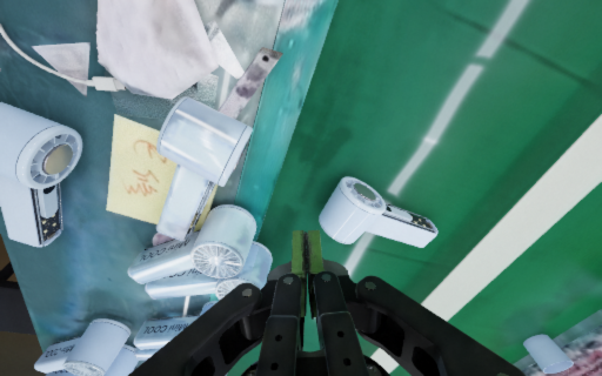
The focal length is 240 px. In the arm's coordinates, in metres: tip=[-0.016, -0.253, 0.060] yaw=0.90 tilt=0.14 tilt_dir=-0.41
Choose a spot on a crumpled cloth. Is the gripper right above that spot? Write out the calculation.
Crumpled cloth: at (139, 46)
Going straight down, the gripper lands at: (297, 156)
Gap right in the picture ≈ -0.116 m
Gap up in the picture ≈ 0.119 m
Picture right, in the arm's axes = (cos(yaw), sin(yaw)) = (cos(0.90), sin(0.90)) = (0.622, 0.783)
Picture up, in the arm's axes = (-sin(yaw), cos(yaw)) = (-0.783, 0.622)
Move = gap right × picture right + gap up × picture up = -0.116 × (0.622, 0.783) + 0.119 × (-0.783, 0.622) = (-0.165, -0.017) m
Goal = tip + move = (-0.016, -0.253) + (-0.165, -0.017) = (-0.181, -0.270) m
Distance to move = √((-0.165)² + (-0.017)²) = 0.166 m
Lined up (within 0.02 m)? 0.166 ≥ 0.02, so no
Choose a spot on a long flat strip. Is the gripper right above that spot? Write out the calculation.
Long flat strip: at (254, 79)
Going straight down, the gripper lands at: (297, 156)
Gap right in the picture ≈ -0.033 m
Gap up in the picture ≈ 0.089 m
Picture right, in the arm's axes = (cos(yaw), sin(yaw)) = (cos(0.90), sin(0.90)) = (0.622, 0.783)
Picture up, in the arm's axes = (-sin(yaw), cos(yaw)) = (-0.783, 0.622)
Move = gap right × picture right + gap up × picture up = -0.033 × (0.622, 0.783) + 0.089 × (-0.783, 0.622) = (-0.090, 0.030) m
Goal = tip + move = (-0.016, -0.253) + (-0.090, 0.030) = (-0.106, -0.223) m
Distance to move = √((-0.090)² + 0.030²) = 0.095 m
Lined up (within 0.02 m)? 0.095 ≥ 0.02, so no
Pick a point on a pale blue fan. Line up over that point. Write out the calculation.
Pale blue fan: at (203, 133)
Going straight down, the gripper lands at: (297, 156)
Gap right in the picture ≈ -0.071 m
Gap up in the picture ≈ 0.059 m
Picture right, in the arm's axes = (cos(yaw), sin(yaw)) = (cos(0.90), sin(0.90)) = (0.622, 0.783)
Picture up, in the arm's axes = (-sin(yaw), cos(yaw)) = (-0.783, 0.622)
Move = gap right × picture right + gap up × picture up = -0.071 × (0.622, 0.783) + 0.059 × (-0.783, 0.622) = (-0.090, -0.019) m
Goal = tip + move = (-0.016, -0.253) + (-0.090, -0.019) = (-0.106, -0.272) m
Distance to move = √((-0.090)² + (-0.019)²) = 0.092 m
Lined up already (within 0.02 m)? 0.092 ≥ 0.02, so no
